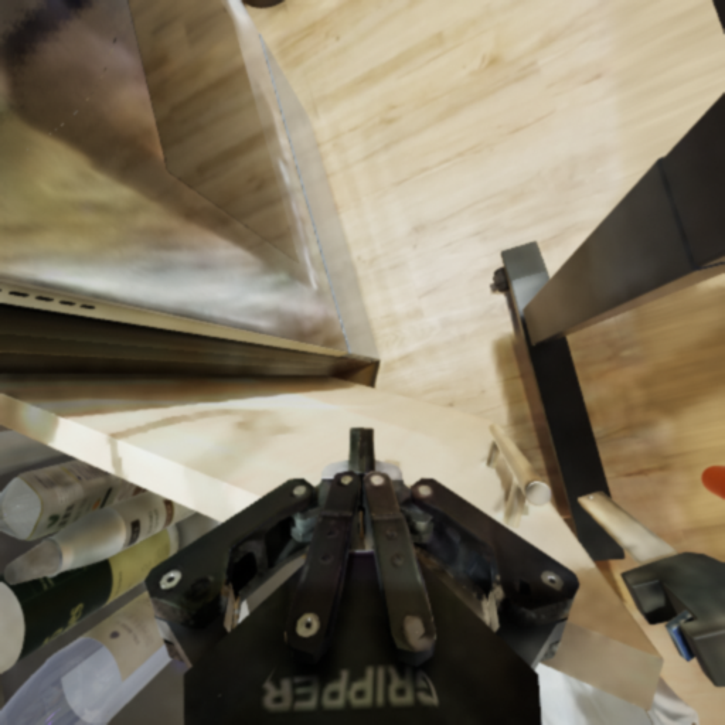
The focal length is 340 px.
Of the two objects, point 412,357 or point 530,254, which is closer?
point 530,254

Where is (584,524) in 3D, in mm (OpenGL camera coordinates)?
(439, -321, -670)

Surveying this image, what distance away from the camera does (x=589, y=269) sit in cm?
35.9

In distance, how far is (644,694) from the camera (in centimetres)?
11.5

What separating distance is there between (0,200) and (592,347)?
923 millimetres

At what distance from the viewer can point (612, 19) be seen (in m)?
0.780

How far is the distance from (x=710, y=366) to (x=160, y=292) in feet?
3.245

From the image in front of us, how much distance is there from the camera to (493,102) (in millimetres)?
846

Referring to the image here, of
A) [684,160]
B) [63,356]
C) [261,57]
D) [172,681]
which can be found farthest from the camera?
[261,57]

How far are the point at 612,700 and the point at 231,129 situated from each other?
0.972 m

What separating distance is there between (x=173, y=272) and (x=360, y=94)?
0.975 metres

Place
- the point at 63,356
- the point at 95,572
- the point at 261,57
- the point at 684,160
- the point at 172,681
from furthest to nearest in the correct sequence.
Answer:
the point at 261,57 > the point at 172,681 > the point at 95,572 > the point at 63,356 > the point at 684,160

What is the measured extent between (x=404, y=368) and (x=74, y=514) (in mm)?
681

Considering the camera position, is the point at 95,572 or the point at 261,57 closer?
the point at 95,572

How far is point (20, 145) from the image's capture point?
0.593ft

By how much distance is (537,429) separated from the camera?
2.596ft

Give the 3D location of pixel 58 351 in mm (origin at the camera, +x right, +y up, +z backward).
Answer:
(-222, 8, -247)

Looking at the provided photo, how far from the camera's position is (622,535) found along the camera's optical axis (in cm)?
20.5

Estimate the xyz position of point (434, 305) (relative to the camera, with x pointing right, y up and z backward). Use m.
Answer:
(0.183, 0.147, -0.868)

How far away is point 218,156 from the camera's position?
0.386 metres

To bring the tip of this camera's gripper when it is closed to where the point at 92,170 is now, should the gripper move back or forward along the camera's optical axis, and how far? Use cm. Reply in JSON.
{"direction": "forward", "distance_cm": 3.6}

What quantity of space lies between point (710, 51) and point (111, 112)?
115.4cm

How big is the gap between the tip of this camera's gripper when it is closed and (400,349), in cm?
71.6

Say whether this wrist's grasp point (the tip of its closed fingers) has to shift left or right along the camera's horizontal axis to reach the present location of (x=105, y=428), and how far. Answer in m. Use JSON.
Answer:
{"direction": "left", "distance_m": 0.147}

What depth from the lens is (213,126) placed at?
0.395 metres

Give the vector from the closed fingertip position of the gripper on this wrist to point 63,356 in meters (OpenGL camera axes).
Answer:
(-0.230, 0.049, -0.077)

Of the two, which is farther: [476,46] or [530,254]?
[476,46]
